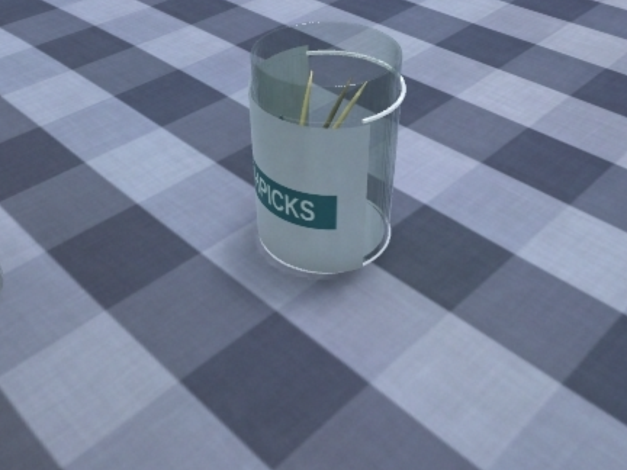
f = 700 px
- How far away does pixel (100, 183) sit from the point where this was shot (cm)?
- 28.1cm
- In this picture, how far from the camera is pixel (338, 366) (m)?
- 0.208m
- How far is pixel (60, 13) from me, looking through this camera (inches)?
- 16.4in
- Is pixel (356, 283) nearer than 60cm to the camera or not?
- yep
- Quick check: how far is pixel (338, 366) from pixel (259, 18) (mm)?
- 262mm
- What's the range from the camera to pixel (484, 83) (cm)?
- 34.3cm
